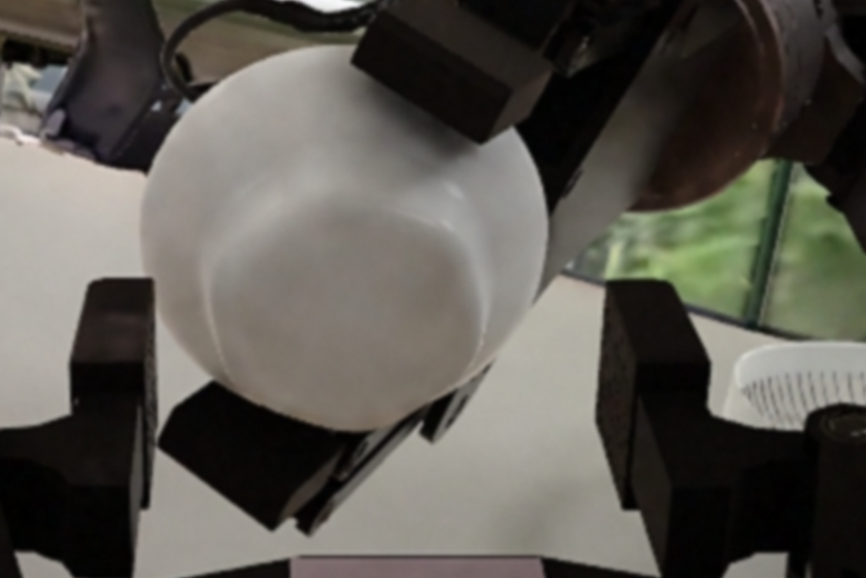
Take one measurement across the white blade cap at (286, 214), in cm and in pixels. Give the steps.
True size ~ 4.9 cm
Edge pixels: (160, 148), (515, 334)
Size in pixels = sqrt((515 - 160)**2 + (334 - 148)**2) = 401 px
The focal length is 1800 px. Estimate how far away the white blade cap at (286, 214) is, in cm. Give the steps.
Distance = focal length * true size / size in pixels = 1800 * 4.9 / 401 = 22.0 cm
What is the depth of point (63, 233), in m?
1.14
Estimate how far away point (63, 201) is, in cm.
124.8
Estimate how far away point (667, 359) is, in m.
0.18
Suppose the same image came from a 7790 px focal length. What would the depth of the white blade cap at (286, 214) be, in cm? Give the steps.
Distance = focal length * true size / size in pixels = 7790 * 4.9 / 401 = 95.2 cm
